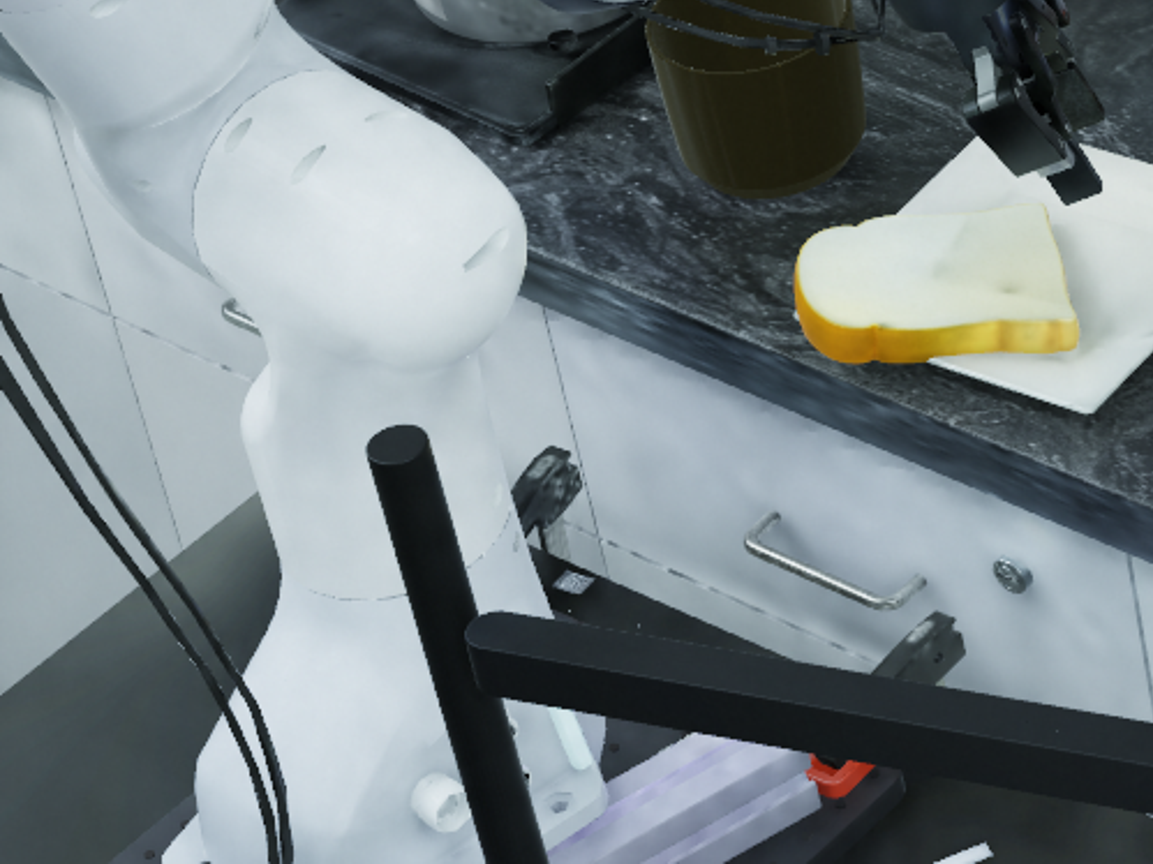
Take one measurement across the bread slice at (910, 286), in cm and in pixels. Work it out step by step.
Actual size ≈ 13.4 cm
Opposite edges: (795, 295), (1065, 276)
Apparent size = √((1065 − 795)² + (295 − 276)²) = 271 px
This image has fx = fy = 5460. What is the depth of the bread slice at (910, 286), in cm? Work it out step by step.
Depth = focal length × actual size / apparent size = 5460 × 13.4 / 271 = 270.0 cm
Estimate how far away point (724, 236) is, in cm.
281.8
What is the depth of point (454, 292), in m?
2.316
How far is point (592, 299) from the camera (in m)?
2.822
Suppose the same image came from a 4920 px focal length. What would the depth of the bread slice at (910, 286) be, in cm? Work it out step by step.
Depth = focal length × actual size / apparent size = 4920 × 13.4 / 271 = 243.3 cm
